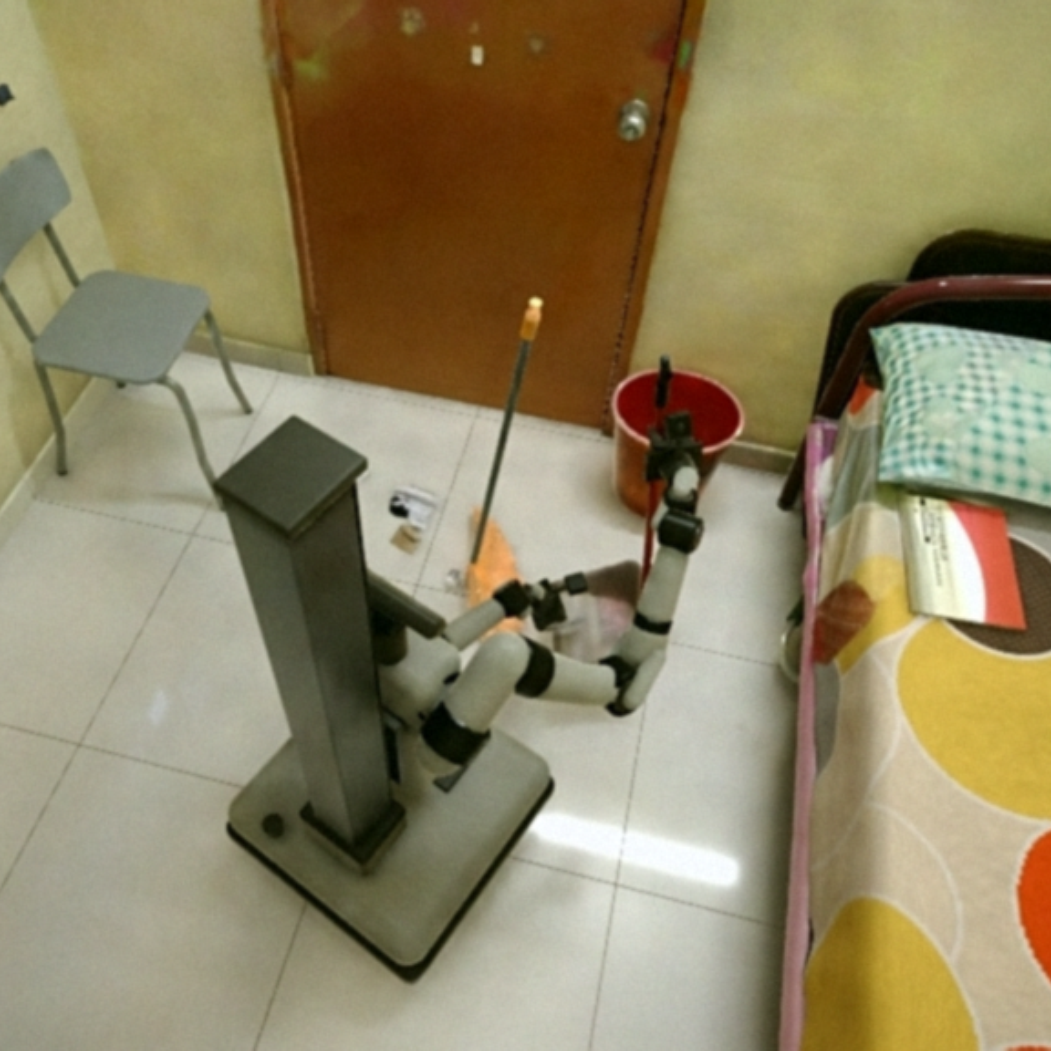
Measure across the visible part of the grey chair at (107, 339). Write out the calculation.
Actual size ≈ 45.2 cm
Edge pixels: (34, 371), (209, 296)
Apparent size = √((209 - 34)² + (371 - 296)²) = 190 px
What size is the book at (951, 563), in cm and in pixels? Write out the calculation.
Actual size ≈ 20.7 cm
Edge pixels: (903, 569), (1012, 556)
Apparent size = √((1012 - 903)² + (569 - 556)²) = 110 px
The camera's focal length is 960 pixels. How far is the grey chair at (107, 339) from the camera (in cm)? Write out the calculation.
Distance = focal length × actual size / apparent size = 960 × 45.2 / 190 = 228.4 cm
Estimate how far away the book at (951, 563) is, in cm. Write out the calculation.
Distance = focal length × actual size / apparent size = 960 × 20.7 / 110 = 180.7 cm
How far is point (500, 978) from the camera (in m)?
1.85
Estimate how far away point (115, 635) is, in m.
2.29
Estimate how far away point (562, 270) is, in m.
2.33
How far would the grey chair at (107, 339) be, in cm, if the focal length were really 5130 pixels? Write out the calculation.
Distance = focal length × actual size / apparent size = 5130 × 45.2 / 190 = 1220.4 cm
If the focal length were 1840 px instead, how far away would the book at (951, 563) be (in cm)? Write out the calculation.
Distance = focal length × actual size / apparent size = 1840 × 20.7 / 110 = 346.3 cm
